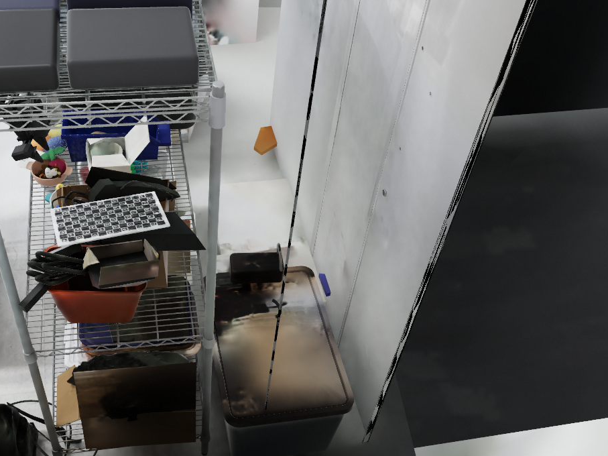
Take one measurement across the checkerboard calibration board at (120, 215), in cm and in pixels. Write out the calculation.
Physical size: about 29.6 cm
Edges: (53, 228), (162, 208)
Size in the image = sqrt((162 - 53)^2 + (228 - 208)^2) = 111 px
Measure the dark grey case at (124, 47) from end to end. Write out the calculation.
Physical size: about 25.5 cm
Edges: (67, 49), (196, 46)
Size in the image = sqrt((196 - 67)^2 + (49 - 46)^2) = 129 px
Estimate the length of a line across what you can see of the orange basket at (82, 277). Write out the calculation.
Physical size: about 30.6 cm
Edges: (34, 287), (153, 279)
Size in the image = sqrt((153 - 34)^2 + (287 - 279)^2) = 119 px
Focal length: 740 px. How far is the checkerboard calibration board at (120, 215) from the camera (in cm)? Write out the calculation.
Depth = focal length * physical size / size in the image = 740 * 29.6 / 111 = 197.3 cm
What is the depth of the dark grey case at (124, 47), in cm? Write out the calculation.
Depth = focal length * physical size / size in the image = 740 * 25.5 / 129 = 146.3 cm
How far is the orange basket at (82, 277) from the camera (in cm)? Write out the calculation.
Depth = focal length * physical size / size in the image = 740 * 30.6 / 119 = 190.3 cm
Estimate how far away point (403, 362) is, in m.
3.031
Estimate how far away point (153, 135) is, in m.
2.671
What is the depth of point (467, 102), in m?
1.732
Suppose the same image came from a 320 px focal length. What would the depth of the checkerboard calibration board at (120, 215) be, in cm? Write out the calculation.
Depth = focal length * physical size / size in the image = 320 * 29.6 / 111 = 85.3 cm
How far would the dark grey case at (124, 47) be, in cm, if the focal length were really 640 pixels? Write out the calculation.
Depth = focal length * physical size / size in the image = 640 * 25.5 / 129 = 126.5 cm
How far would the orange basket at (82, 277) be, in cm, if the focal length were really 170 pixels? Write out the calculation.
Depth = focal length * physical size / size in the image = 170 * 30.6 / 119 = 43.7 cm
